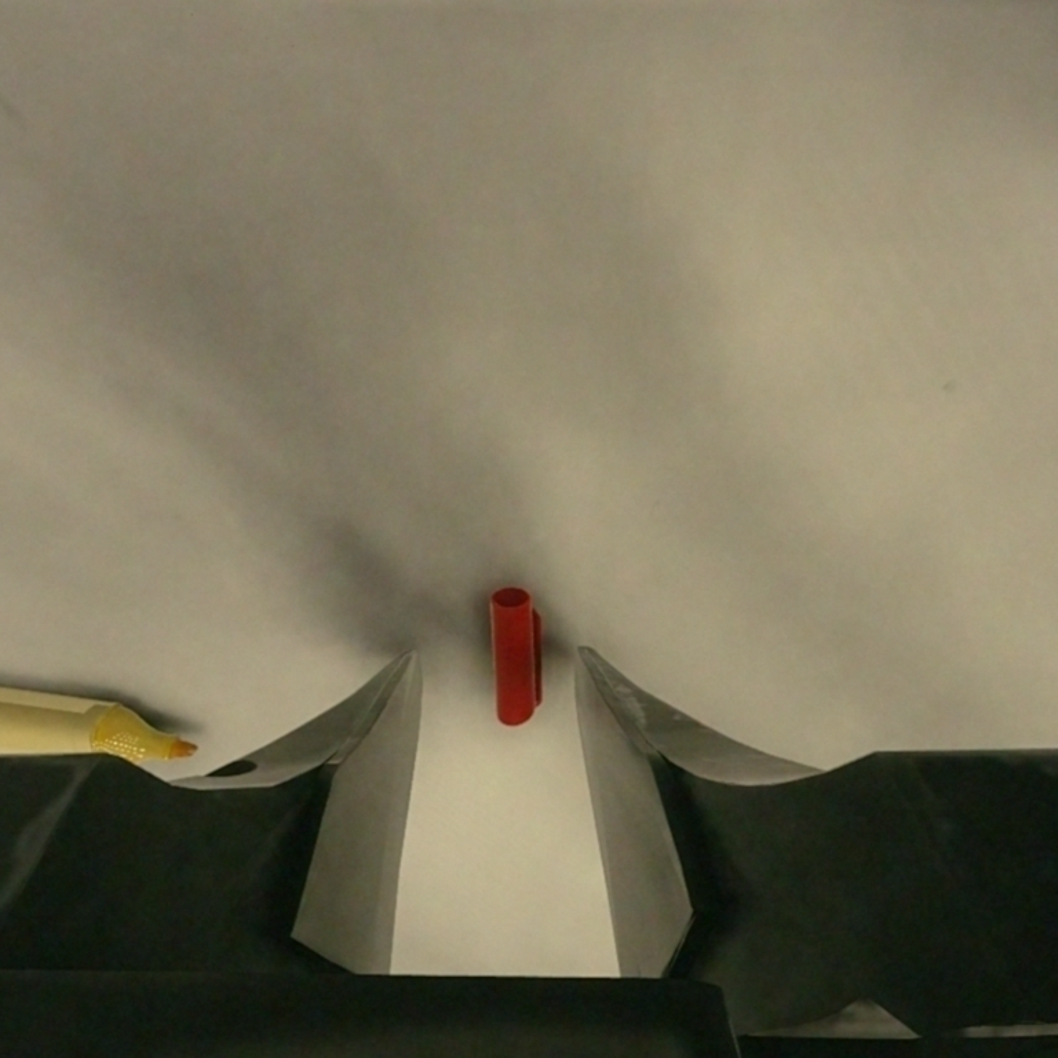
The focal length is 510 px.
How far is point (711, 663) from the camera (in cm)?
15.2
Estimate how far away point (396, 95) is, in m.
0.095
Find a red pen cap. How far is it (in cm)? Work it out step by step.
Position in the image: (522, 663)
Edge pixels: (514, 586), (521, 724)
Size in pixels = √((521 - 514)² + (724 - 586)²) = 138 px
Physical size ≈ 4.1 cm
Depth = focal length × physical size / size in pixels = 510 × 4.1 / 138 = 15.2 cm
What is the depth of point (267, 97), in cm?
9.5
